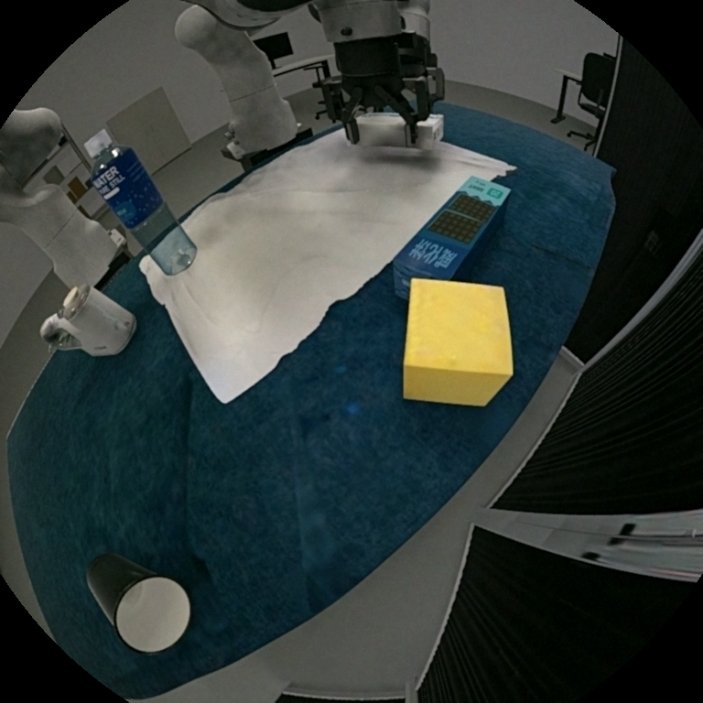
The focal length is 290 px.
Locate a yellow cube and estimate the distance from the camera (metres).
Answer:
(447, 335), 0.177 metres

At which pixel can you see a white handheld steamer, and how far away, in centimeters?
[87, 316], 25.6 centimeters

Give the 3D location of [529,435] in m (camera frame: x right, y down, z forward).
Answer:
(0.612, 0.288, 0.824)

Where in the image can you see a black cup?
(156, 609)

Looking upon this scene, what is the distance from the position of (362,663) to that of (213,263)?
119.7 cm

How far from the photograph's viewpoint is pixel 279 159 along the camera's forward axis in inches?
19.50

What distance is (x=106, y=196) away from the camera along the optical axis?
8.38 inches

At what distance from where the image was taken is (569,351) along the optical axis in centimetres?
84.1

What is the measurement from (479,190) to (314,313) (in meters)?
0.236

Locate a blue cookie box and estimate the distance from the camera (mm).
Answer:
(470, 213), 253 mm

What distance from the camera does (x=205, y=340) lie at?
11.71 inches

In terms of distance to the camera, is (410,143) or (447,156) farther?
(447,156)

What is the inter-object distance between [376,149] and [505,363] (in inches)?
18.93

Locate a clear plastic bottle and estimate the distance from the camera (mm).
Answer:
[132,200], 235 mm

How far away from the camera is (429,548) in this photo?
2.373ft

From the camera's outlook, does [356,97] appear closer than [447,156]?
Yes

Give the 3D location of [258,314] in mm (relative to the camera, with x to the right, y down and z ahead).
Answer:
(-102, -41, 302)

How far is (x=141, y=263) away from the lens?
0.410 metres

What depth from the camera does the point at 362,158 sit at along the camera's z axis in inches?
16.97

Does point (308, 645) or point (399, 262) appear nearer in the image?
point (399, 262)

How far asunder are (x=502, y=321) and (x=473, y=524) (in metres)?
0.757

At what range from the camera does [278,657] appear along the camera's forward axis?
571 mm
